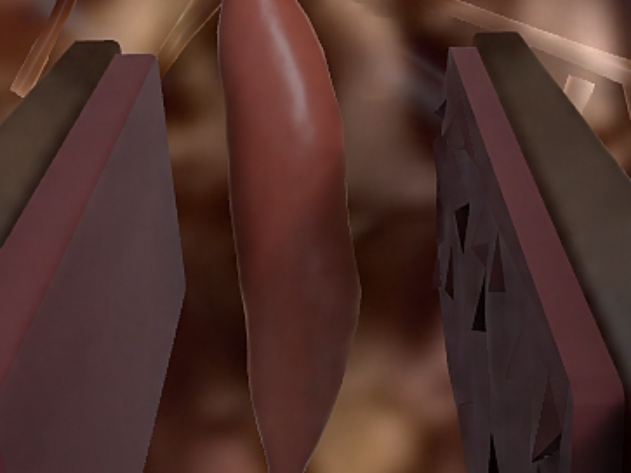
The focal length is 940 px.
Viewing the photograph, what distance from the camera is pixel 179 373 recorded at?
3.40 inches

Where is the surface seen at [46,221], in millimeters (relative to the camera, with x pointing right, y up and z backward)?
(-14, 1, -48)

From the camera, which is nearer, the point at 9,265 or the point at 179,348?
the point at 9,265

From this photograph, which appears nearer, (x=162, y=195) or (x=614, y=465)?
(x=614, y=465)

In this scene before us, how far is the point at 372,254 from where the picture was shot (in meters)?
0.08

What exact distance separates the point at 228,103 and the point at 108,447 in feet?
0.10

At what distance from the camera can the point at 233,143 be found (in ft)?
0.24

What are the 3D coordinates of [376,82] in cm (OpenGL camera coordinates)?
(0.5, 1.3, -8.2)

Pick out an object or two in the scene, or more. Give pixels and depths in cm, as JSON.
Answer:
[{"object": "dried red pepper", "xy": [306, 247], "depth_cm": 7.5}]

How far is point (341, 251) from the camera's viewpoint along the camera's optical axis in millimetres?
77

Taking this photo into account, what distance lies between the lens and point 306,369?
78 millimetres

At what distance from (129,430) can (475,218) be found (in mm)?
25

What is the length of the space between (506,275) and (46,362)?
0.02m

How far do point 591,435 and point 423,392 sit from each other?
0.05 meters

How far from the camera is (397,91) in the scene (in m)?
0.08

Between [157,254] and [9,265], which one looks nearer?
[9,265]

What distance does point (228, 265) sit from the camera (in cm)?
8.7

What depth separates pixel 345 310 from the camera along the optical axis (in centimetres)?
7.7
